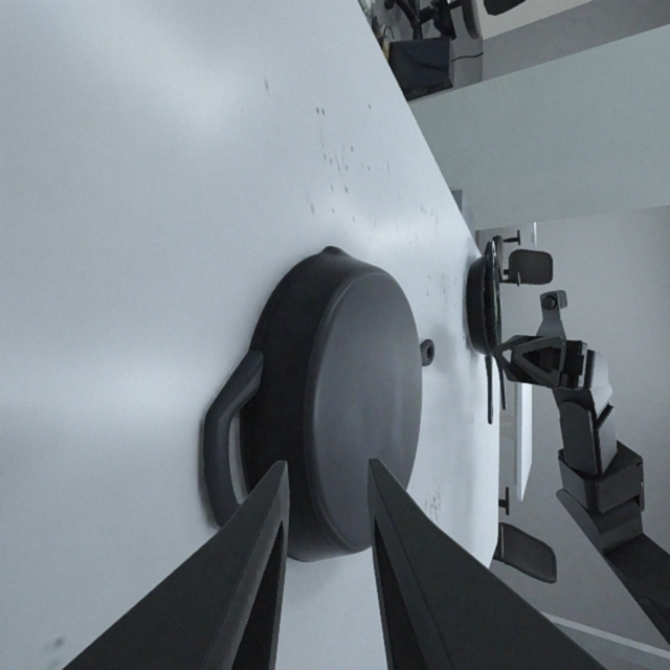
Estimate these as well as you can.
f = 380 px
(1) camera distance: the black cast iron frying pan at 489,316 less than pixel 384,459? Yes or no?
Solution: No
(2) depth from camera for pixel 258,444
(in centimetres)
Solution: Around 19.4 cm
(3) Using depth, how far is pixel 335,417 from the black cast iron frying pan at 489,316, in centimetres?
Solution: Around 57.7 cm
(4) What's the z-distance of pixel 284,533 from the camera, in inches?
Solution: Around 3.7 in
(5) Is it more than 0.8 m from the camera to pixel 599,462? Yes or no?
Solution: No
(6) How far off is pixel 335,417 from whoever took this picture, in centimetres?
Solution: Around 21.2 cm
